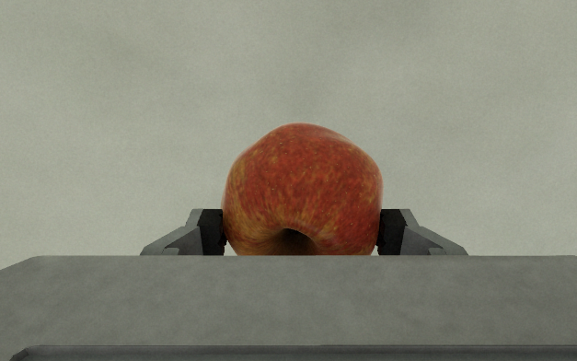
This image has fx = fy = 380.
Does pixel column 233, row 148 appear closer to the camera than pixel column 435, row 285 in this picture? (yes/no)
No
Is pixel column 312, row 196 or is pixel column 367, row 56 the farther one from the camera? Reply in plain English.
Pixel column 367, row 56 is further.
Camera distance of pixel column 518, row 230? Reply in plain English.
Around 33.3 cm.
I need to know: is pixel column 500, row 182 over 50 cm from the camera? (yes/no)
No
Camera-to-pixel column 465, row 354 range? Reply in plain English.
Estimated at 9.2 cm.
